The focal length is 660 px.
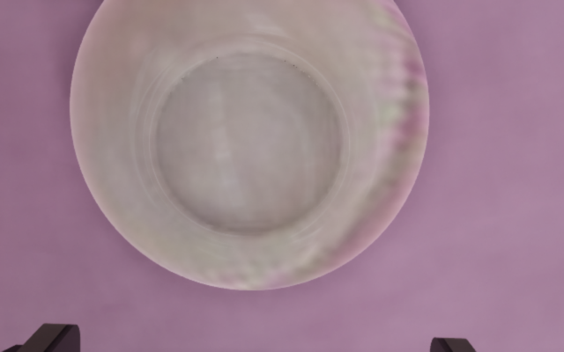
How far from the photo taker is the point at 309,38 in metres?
0.168

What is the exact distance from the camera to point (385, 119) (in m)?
0.177

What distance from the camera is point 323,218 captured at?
180 millimetres

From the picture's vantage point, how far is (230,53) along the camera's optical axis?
167mm

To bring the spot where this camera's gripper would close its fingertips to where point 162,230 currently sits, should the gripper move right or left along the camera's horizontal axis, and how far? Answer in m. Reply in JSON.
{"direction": "left", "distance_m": 0.027}

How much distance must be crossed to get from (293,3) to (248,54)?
0.018 metres

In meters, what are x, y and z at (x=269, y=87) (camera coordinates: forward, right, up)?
(0.171, -0.003, 0.023)

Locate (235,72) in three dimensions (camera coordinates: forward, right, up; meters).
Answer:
(0.170, -0.012, 0.027)

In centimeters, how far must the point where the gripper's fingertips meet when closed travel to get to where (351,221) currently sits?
5.3

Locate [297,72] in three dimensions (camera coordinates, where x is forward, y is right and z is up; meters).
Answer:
(0.170, 0.004, 0.027)

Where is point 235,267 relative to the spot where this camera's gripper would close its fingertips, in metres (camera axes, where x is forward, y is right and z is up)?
(0.038, -0.007, 0.017)

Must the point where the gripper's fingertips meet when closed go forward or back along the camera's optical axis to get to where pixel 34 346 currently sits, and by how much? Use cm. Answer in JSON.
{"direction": "back", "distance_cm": 2.1}

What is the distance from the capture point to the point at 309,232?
0.596 ft

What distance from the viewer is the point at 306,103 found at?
17.2 cm

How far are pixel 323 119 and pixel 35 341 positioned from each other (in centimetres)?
8.8

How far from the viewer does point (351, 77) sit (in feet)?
0.562

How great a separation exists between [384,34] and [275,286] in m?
0.081

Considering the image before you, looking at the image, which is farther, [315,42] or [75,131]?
[75,131]

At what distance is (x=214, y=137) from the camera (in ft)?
0.572

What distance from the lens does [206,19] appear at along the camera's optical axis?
16.7 centimetres

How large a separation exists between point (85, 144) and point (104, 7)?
4.1 centimetres

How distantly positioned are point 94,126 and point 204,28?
0.042m

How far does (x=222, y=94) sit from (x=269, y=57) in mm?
16
